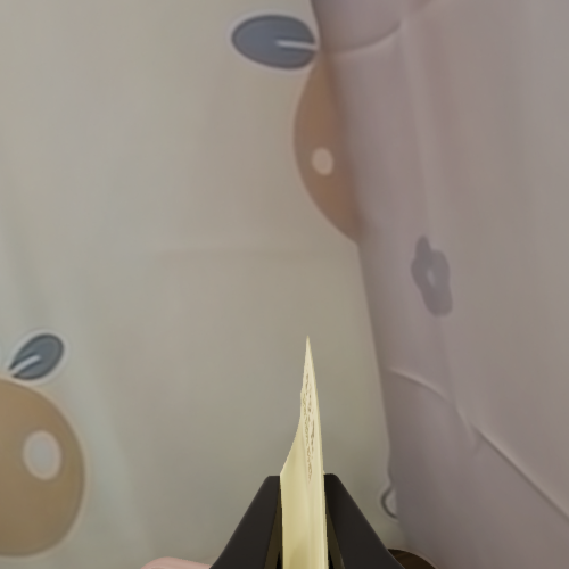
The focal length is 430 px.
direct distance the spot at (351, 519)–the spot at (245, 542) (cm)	2
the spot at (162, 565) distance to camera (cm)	28
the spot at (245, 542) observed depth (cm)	7
